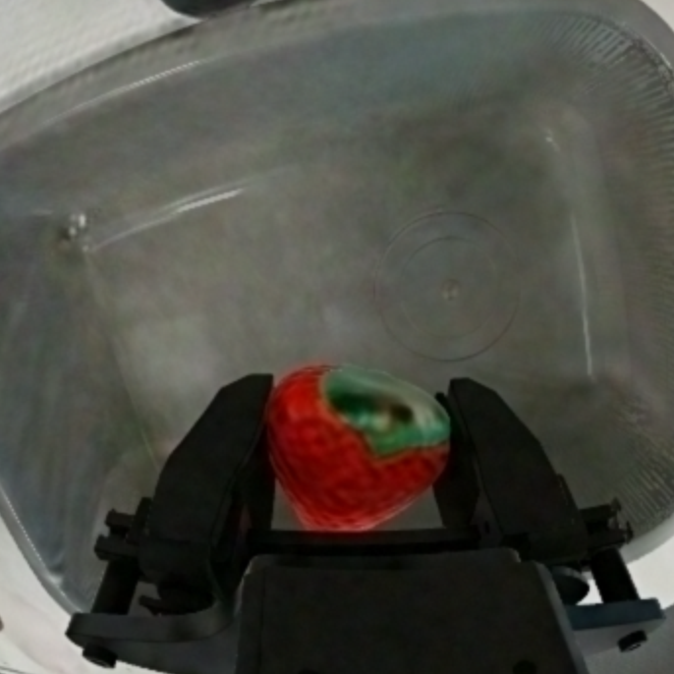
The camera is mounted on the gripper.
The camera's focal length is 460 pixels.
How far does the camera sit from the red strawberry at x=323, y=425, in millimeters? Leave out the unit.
83
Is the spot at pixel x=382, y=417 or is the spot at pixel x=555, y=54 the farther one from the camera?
spot at pixel x=555, y=54
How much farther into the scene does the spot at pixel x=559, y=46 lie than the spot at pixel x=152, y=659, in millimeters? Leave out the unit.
44
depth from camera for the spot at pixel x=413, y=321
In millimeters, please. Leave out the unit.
172
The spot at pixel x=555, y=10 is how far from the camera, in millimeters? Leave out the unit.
82
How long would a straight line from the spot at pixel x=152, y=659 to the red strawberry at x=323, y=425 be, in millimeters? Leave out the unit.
52
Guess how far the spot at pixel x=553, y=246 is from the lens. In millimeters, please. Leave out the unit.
164
